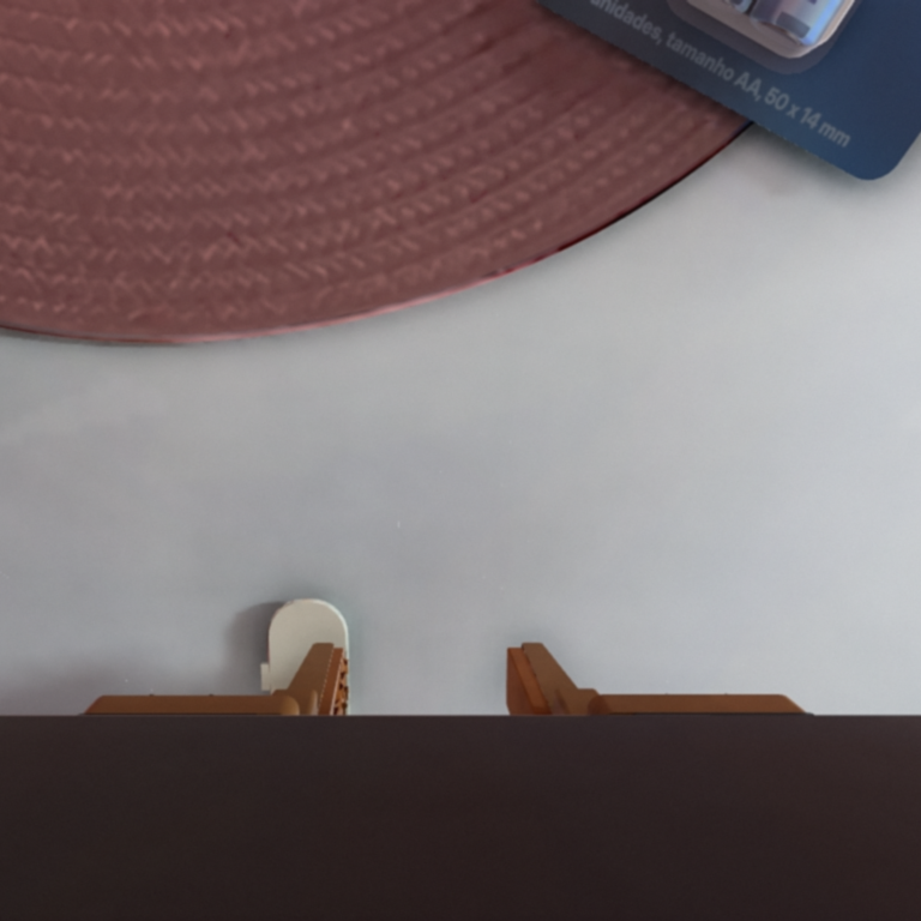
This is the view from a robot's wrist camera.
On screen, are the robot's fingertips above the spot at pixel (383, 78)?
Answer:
No.
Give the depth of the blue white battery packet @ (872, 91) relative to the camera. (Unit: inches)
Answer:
About 6.5 inches.
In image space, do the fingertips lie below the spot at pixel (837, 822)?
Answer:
No.
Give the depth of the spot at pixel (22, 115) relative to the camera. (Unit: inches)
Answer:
About 6.9 inches.
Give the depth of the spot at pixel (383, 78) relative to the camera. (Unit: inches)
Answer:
About 6.8 inches.
